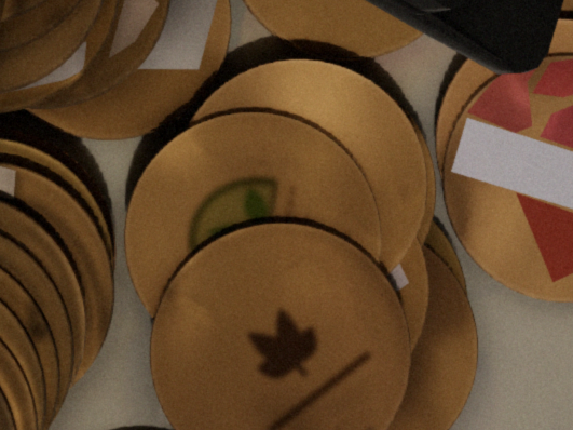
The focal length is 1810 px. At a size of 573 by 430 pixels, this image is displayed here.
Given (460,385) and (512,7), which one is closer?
(512,7)

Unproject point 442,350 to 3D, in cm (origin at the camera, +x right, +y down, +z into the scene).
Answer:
(3.4, 3.0, 39.8)

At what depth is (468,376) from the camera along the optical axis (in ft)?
1.305

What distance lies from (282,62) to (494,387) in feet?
0.285

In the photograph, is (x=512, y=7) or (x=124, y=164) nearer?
(x=512, y=7)

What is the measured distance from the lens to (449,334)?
399 mm

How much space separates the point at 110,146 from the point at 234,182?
0.109 feet

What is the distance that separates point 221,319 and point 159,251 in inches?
0.80

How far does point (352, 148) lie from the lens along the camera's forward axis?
0.398 metres

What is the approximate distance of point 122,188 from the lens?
1.334 feet

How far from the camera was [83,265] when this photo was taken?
1.269 feet

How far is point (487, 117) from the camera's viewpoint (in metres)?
0.407

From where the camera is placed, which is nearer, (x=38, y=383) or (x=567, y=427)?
(x=38, y=383)

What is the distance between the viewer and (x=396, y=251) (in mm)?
394

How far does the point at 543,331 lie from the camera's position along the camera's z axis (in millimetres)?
408

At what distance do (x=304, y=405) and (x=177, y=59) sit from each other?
0.085 meters

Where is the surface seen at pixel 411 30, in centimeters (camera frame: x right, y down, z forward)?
(2.9, -4.2, 41.4)
